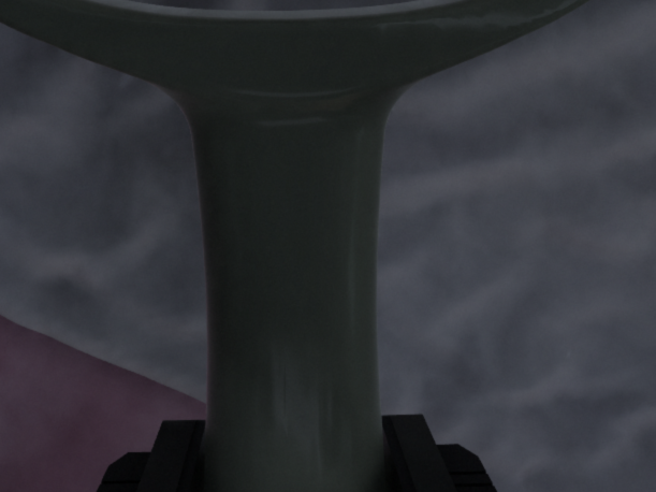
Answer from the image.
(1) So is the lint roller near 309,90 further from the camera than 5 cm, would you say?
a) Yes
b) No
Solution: a
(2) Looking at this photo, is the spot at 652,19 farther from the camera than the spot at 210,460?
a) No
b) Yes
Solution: b
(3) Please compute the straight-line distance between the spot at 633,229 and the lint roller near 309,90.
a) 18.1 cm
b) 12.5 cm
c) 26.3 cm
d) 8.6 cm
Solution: b
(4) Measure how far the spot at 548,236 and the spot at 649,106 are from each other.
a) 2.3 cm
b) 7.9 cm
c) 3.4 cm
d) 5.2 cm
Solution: c
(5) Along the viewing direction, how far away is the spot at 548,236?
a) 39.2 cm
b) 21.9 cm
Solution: b
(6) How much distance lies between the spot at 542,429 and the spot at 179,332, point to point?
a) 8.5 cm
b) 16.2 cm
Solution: a
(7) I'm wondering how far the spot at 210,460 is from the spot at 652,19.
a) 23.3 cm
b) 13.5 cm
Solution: b
